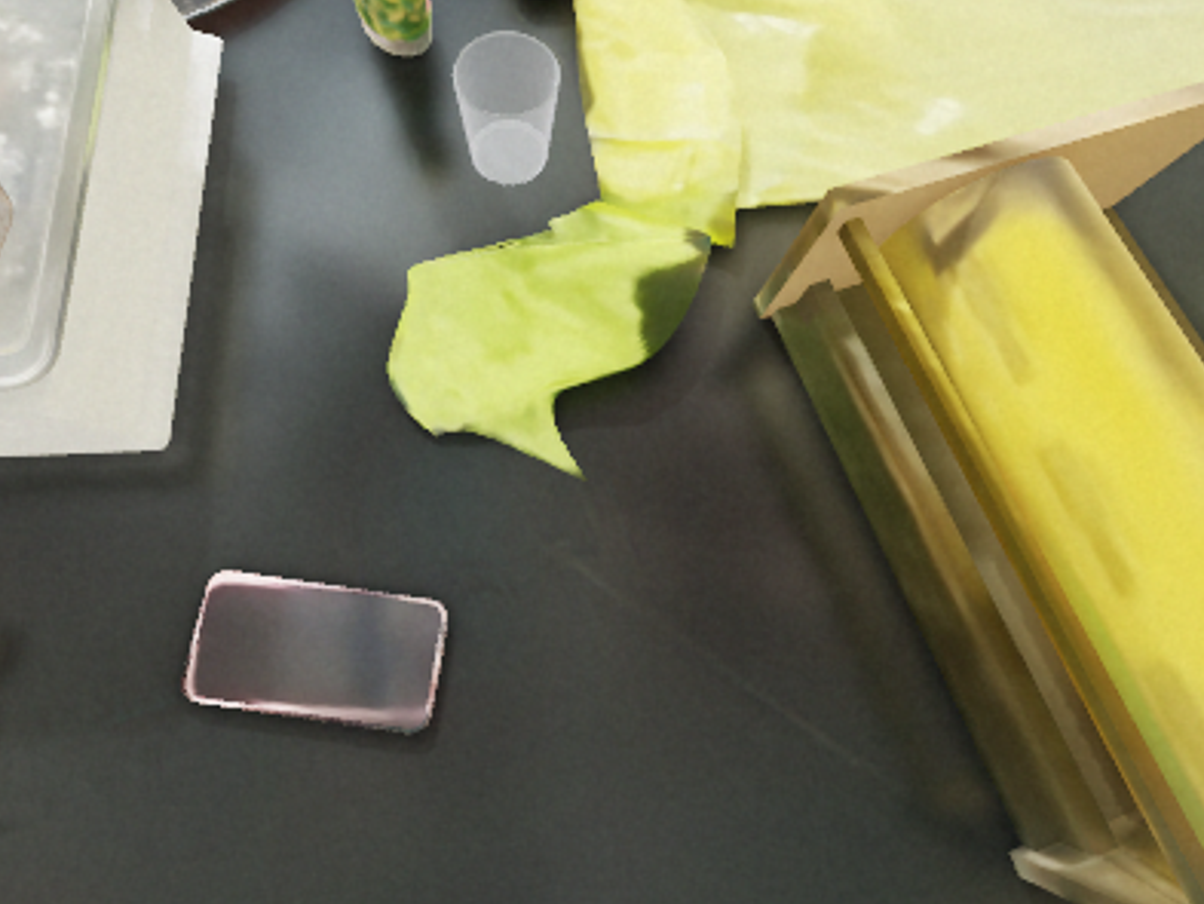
Tip to tip, the smartphone located at 356,648 measures about 0.16 metres.
Side to side, the width of the small clear plastic cup located at 516,136 is about 0.07 metres.
The green cloth located at 537,317 lies at a distance from the wooden dispenser located at 840,280 of about 0.22 metres.
